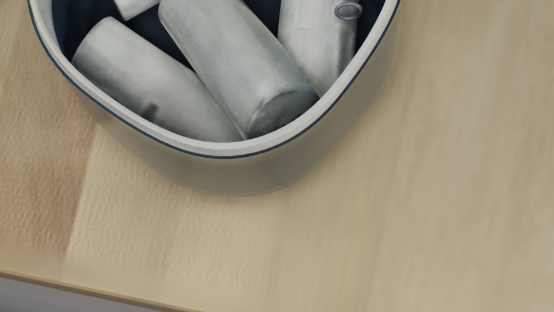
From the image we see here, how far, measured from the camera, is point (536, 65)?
836 millimetres

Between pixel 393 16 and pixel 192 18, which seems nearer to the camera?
pixel 393 16

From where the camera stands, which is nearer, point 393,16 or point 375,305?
point 393,16

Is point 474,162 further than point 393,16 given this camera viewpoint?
Yes

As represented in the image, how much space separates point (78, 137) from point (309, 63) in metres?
0.108

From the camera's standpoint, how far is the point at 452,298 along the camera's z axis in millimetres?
820

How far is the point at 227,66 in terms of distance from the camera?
2.578 feet

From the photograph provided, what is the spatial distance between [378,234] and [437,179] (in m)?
0.033

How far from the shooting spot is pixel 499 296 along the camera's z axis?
819mm

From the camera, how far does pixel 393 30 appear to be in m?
0.770

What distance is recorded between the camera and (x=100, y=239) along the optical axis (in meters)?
0.829

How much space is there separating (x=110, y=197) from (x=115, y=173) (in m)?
0.011

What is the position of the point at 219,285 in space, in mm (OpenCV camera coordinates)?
(-24, 54, 824)

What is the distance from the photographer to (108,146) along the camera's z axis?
836mm

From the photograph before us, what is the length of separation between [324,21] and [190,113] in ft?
0.216

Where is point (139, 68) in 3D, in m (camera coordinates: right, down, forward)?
(-0.056, -0.035, 0.804)

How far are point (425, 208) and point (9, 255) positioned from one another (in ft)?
0.575

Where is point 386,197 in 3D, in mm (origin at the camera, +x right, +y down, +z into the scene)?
(46, 17, 828)

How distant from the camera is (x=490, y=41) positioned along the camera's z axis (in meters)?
0.838

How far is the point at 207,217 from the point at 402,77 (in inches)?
3.98

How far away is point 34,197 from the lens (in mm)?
833
